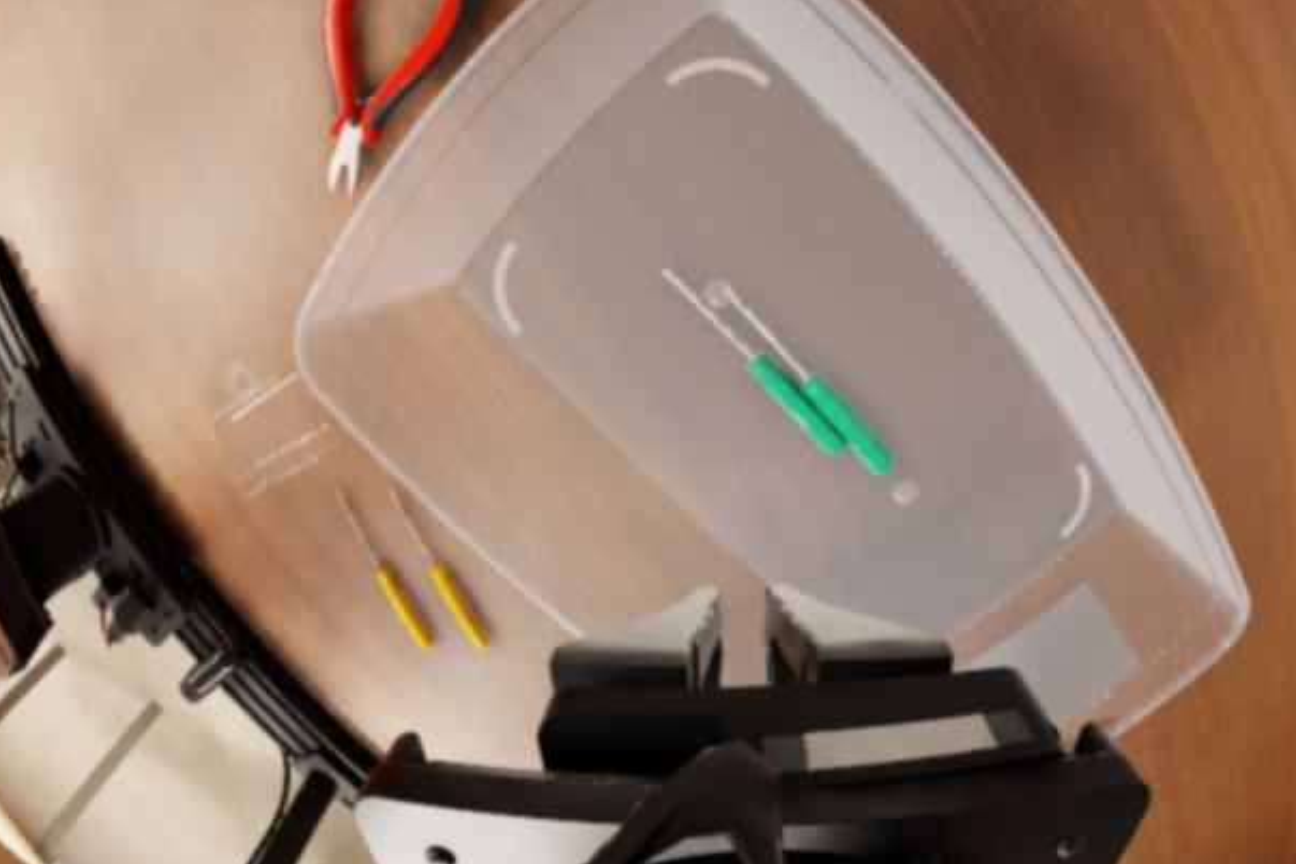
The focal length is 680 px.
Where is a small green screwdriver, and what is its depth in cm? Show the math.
Position in the image: (783, 381)
Edge pixels: (666, 270), (844, 448)
Size in the image = sqrt((844 - 666)**2 + (448 - 270)**2) = 252 px
True size ~ 10.2 cm
Depth = focal length * true size / size in the image = 680 * 10.2 / 252 = 27.5 cm
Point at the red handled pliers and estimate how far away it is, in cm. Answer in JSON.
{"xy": [347, 106], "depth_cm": 22.0}
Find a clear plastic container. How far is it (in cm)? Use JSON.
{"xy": [637, 435], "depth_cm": 28.7}
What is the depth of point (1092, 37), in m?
0.21
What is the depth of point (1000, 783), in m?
0.07
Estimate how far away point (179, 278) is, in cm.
26.2
